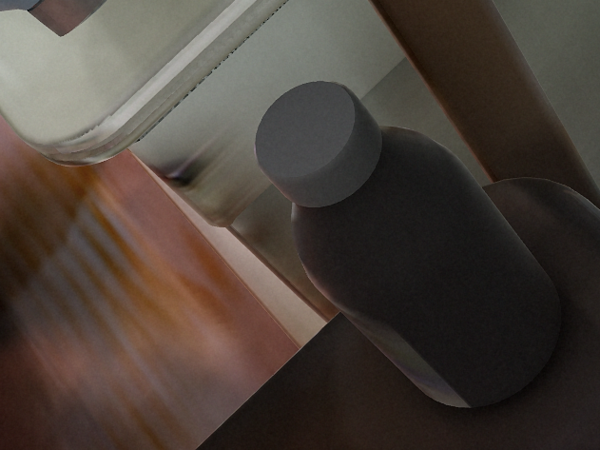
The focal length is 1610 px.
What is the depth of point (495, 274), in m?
0.52
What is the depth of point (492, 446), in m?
0.56
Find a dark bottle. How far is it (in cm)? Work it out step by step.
Pixel: (496, 323)
Endpoints: (363, 333), (501, 213)
Span in the image = sqrt((501 - 363)**2 + (333 - 213)**2) = 183 px
True span ~ 6.0 cm
Depth = focal length * true span / span in the image = 1610 * 6.0 / 183 = 52.8 cm
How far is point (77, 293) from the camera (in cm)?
128.1
